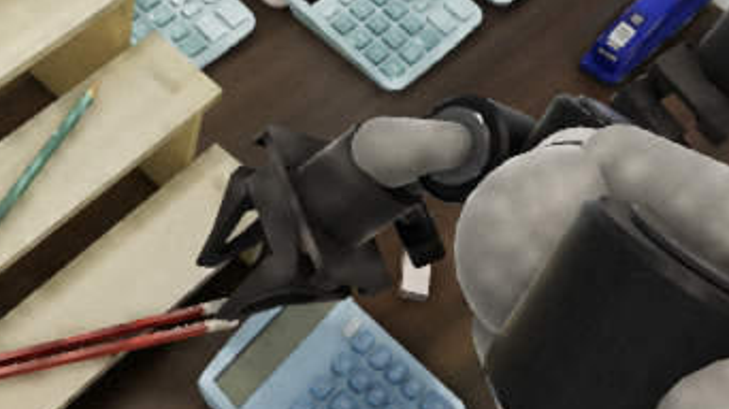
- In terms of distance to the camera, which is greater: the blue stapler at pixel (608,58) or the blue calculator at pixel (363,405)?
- the blue stapler
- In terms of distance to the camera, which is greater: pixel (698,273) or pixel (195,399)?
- pixel (195,399)
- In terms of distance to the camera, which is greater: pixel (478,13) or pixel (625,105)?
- pixel (478,13)
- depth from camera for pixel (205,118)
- 996 mm
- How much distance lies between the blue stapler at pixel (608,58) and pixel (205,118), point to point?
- 330 mm
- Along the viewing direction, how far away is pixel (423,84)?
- 1054 mm
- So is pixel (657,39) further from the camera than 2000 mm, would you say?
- no
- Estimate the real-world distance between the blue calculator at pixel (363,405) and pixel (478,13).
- 369 mm
